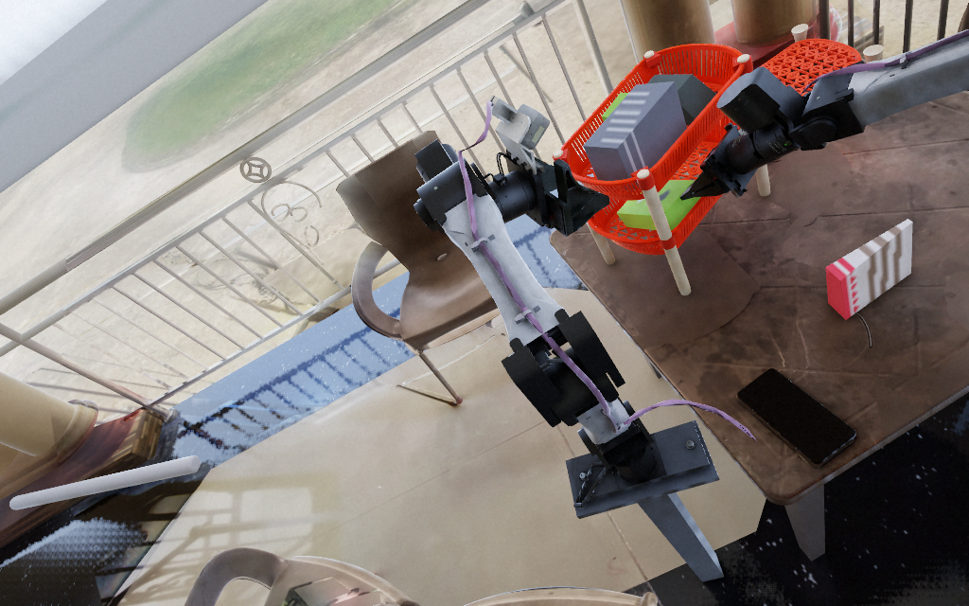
Operator: The black phone at <766, 397> width?
A. 7.4 centimeters
B. 11.5 centimeters
Robot: A
Operator: Let me know the depth of the black phone at <766, 397>.
A. 39.4 centimeters
B. 84.4 centimeters
C. 18.4 centimeters
Robot: B
